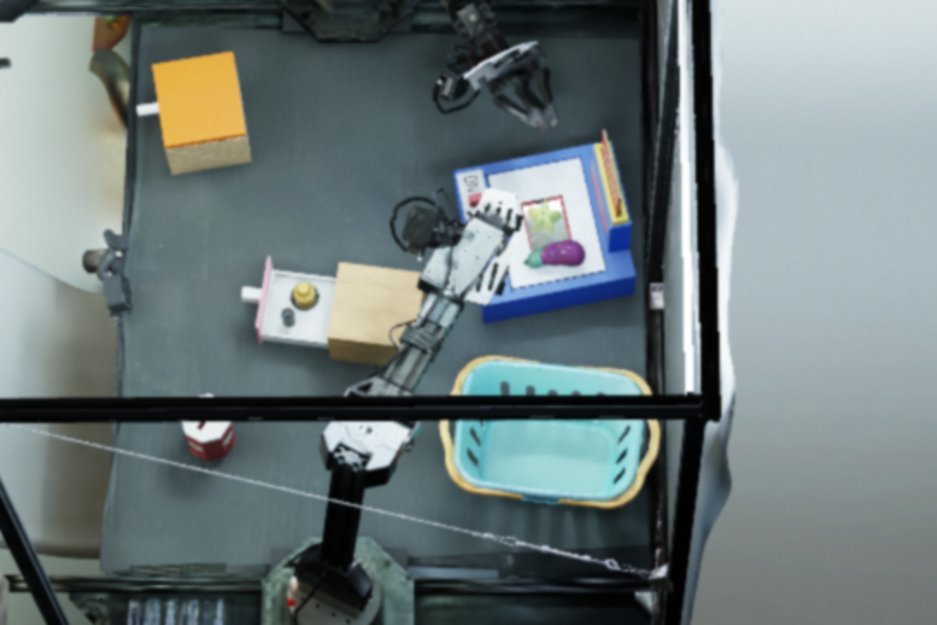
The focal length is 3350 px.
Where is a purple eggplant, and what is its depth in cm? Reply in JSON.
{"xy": [537, 259], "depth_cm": 457.0}
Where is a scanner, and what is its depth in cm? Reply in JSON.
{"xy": [527, 297], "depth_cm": 458.0}
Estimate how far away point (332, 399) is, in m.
3.255
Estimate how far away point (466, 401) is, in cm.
324.9
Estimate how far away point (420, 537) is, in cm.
454.6
